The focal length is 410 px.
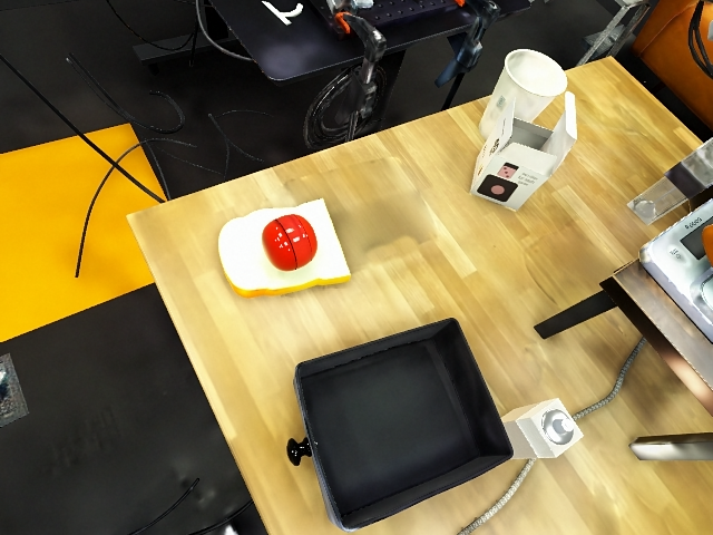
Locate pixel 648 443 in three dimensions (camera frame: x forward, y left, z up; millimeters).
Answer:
(424, -305, -183)

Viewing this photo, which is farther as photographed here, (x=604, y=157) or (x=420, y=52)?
(x=420, y=52)

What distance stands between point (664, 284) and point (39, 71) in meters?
1.848

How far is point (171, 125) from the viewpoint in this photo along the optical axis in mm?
1408

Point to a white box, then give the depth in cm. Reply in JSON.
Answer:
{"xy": [523, 151], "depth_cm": 48.6}

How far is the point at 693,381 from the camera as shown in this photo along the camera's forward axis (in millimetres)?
341

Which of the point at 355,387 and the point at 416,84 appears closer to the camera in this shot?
the point at 355,387

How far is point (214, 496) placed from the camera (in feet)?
3.147

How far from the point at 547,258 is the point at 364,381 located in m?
0.306

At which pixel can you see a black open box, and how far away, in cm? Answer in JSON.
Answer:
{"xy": [360, 434], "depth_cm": 39.4}

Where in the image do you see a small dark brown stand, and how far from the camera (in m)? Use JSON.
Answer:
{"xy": [699, 360], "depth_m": 0.341}

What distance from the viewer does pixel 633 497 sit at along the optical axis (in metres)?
0.425

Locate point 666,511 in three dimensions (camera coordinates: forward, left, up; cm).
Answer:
(42.5, -32.4, -25.4)

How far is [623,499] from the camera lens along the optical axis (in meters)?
0.422

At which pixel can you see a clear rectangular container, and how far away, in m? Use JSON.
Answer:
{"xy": [653, 201], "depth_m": 0.584}

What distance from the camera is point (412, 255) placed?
50.4 cm

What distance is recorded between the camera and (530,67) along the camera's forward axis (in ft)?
1.894

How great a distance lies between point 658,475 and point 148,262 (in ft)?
1.957

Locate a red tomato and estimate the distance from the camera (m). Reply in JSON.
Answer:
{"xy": [299, 240], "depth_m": 0.403}

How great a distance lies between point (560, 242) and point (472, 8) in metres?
0.481

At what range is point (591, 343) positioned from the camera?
0.498 m

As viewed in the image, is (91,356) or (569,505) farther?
(91,356)
